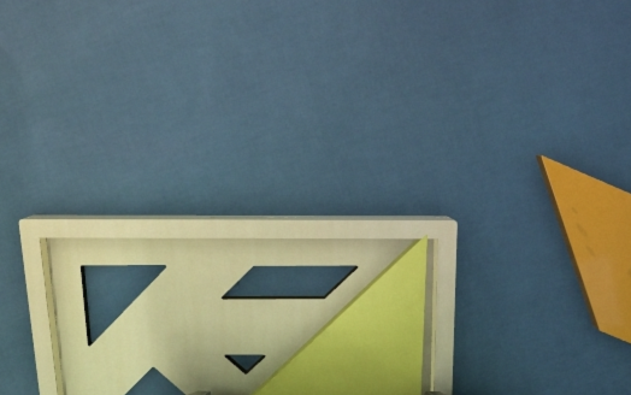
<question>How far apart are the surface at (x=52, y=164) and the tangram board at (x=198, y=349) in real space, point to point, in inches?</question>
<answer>2.9 inches.</answer>
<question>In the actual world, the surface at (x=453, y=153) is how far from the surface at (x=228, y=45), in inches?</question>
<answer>3.0 inches.</answer>
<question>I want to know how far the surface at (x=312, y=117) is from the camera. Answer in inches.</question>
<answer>5.8 inches.</answer>
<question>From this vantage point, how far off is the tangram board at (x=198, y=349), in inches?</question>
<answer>6.1 inches.</answer>
